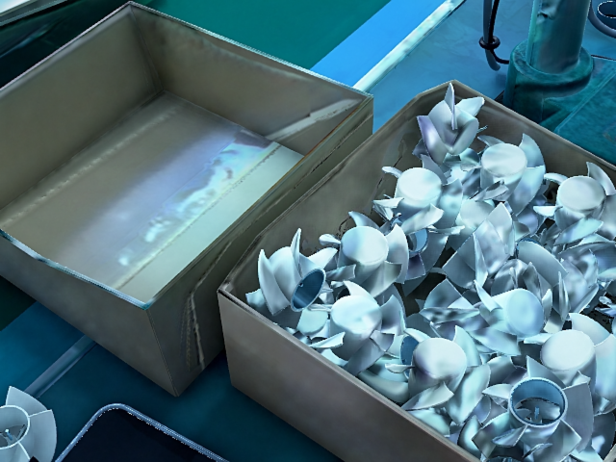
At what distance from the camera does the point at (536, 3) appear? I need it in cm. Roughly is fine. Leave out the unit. 54
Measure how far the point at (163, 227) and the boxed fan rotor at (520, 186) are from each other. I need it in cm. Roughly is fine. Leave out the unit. 21
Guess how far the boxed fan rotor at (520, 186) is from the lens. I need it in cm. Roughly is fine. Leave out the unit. 47
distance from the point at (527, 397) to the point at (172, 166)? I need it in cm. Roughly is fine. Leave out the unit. 29
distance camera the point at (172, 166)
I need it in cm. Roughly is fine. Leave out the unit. 58
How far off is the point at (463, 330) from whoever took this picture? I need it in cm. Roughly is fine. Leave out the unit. 40
